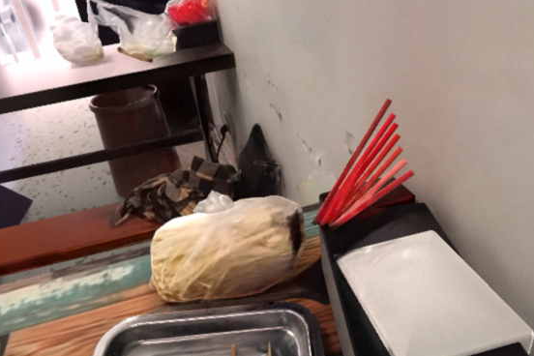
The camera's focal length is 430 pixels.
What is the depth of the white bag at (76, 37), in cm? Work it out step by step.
True size ≈ 14.8 cm
Endpoints: (67, 60), (84, 22)
Size in the image = √((84 - 67)² + (60 - 22)²) = 42 px
Distance = focal length · true size / size in the image = 430 · 14.8 / 42 = 151.5 cm
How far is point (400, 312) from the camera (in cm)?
32.4
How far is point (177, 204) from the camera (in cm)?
109.4
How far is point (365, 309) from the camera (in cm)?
33.4
